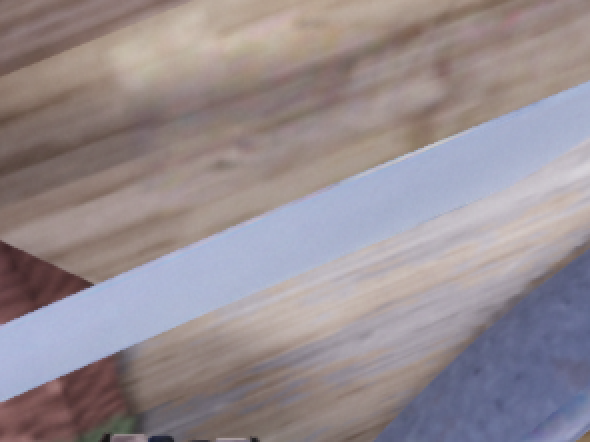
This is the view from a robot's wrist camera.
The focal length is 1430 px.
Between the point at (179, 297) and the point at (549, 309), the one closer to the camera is the point at (179, 297).
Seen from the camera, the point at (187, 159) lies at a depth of 3.6 inches.
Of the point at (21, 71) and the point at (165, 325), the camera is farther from the point at (165, 325).
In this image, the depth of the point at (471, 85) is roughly 3.8 inches.
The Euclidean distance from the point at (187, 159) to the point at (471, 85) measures 0.8 inches.
